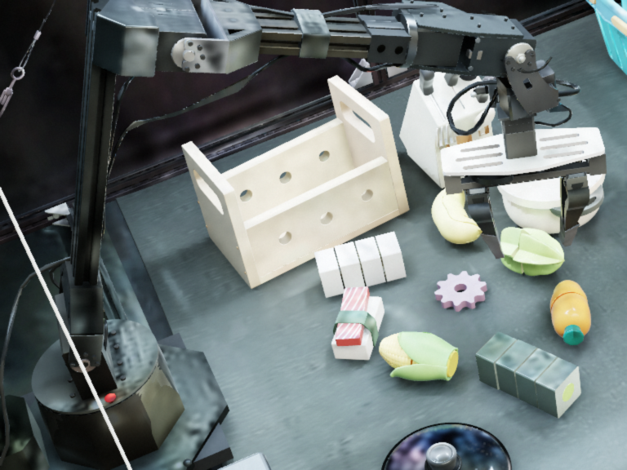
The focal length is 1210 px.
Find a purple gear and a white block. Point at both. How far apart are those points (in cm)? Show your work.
Purple gear: at (473, 290), depth: about 125.3 cm
White block: at (329, 276), depth: about 128.8 cm
Offset across the image: about 15.0 cm
Depth offset = 128.8 - 125.3 = 3.5 cm
Distance = sqrt(offset across the image^2 + depth offset^2) = sqrt(15.0^2 + 3.5^2) = 15.4 cm
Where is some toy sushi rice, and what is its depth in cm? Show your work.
Position in the image: (359, 352)
Edge pixels: (335, 322), (377, 332)
Apparent span = sqrt((377 - 335)^2 + (332 - 322)^2) = 43 px
Real span: about 4.6 cm
Depth = focal length * real span / apparent span = 1210 * 4.6 / 43 = 129.4 cm
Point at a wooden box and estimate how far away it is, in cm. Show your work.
Position in the image: (289, 226)
Edge pixels: (204, 222), (393, 137)
Apparent span = sqrt((393 - 204)^2 + (222 - 137)^2) = 207 px
Real span: about 23.8 cm
Depth = focal length * real span / apparent span = 1210 * 23.8 / 207 = 139.1 cm
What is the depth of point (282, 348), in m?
1.259
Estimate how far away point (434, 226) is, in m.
1.366
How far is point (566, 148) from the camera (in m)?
1.125
